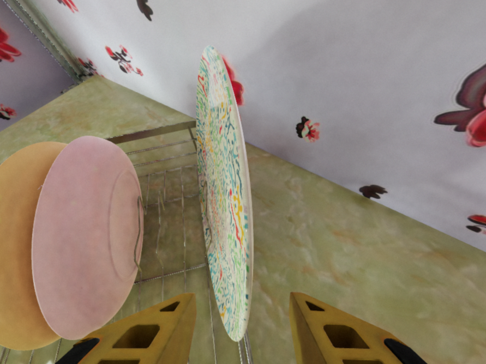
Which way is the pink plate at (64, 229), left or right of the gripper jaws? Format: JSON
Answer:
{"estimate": "left"}
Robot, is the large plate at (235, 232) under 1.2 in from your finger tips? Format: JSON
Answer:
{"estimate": false}
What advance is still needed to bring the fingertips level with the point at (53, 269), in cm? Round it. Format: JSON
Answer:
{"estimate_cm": 4}
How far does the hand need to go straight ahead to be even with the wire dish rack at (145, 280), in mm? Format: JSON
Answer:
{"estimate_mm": 139}
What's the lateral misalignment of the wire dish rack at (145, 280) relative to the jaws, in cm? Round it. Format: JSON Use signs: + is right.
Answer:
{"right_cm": -13}
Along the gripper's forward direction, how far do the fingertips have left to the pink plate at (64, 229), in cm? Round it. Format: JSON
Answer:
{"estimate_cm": 5}
